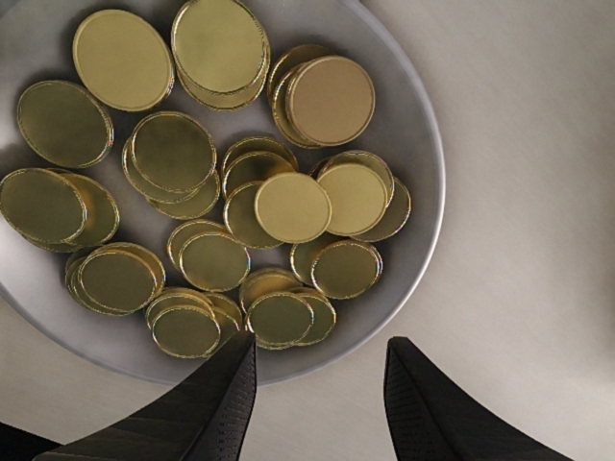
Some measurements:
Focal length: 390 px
Prompt: Sideways distance, fingertips to the gold coin at (x=290, y=207) (cm)? Number only. Count right as positive.
Response: -1.3

Prompt: How deep is the dull brownish-gold coin at (x=322, y=113) relative to the fingertips, in the gripper's pointing direction (cm)? Number only.
Response: 5.3

Prompt: What would it take, sideways and vertically, for the arm to point at the surface at (x=302, y=391) (cm)? Number only. Positive means right and up.
Response: -1.1, -9.1

Prompt: gripper axis vs the surface at (x=88, y=150): inside 5 cm? Yes or no?
Response: no

Prompt: How much left-right adjustment before the fingers are lined up with the surface at (x=21, y=307) (cm)? Number only. Use signs: + is right.
Response: -13.5

